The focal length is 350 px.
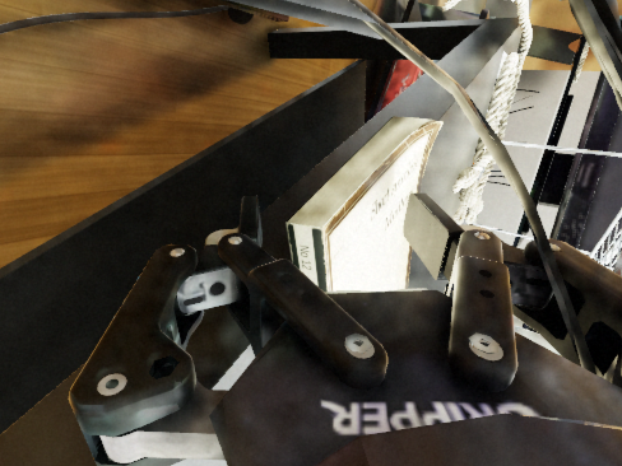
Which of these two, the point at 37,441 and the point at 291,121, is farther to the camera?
the point at 291,121

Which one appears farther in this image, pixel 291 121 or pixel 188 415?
pixel 291 121

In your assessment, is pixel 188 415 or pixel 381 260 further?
pixel 381 260

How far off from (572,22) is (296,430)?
1.81 meters

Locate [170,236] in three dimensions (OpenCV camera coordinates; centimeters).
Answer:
(-15.8, 0.3, 37.4)

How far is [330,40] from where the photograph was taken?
0.68 metres

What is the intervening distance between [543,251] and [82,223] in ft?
1.08

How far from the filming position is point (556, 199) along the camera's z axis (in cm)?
115.2

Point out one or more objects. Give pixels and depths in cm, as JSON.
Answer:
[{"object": "beige rope", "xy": [469, 196], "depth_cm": 48.5}]

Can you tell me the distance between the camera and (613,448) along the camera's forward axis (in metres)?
0.04

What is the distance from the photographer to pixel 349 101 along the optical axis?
2.160 feet

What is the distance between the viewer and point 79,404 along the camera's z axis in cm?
6.1

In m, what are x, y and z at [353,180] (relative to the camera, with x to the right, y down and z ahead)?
(0.016, -0.022, 0.147)

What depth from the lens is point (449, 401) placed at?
7.2 centimetres

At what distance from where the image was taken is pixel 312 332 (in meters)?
0.08

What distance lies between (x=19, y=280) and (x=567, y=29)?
1.77 meters

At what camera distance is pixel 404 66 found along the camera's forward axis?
113.8 centimetres

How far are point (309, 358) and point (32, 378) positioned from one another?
13.11 inches
